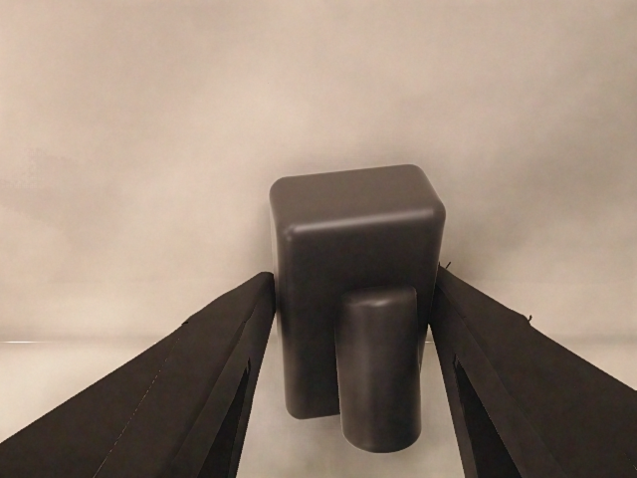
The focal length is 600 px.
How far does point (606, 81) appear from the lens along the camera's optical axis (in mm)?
132

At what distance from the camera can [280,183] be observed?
0.401ft

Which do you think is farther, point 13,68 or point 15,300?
point 15,300

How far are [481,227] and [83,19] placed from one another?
0.346 feet

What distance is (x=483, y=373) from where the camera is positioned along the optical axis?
10.3 centimetres

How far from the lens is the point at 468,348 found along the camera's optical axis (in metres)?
0.111

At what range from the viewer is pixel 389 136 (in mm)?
139

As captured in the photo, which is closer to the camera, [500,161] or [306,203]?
[306,203]

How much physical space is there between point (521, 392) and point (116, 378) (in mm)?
61

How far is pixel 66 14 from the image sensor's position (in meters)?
0.123

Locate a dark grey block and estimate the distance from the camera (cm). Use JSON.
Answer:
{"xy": [368, 297], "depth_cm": 12.0}

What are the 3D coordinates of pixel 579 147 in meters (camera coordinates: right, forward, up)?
(0.062, 0.143, 0.022)

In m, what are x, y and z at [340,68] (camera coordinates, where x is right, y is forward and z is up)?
(0.005, 0.128, 0.036)

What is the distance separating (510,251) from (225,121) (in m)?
0.083

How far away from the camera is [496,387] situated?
96mm

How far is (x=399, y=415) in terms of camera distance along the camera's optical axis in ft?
0.410

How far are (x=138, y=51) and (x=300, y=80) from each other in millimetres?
34
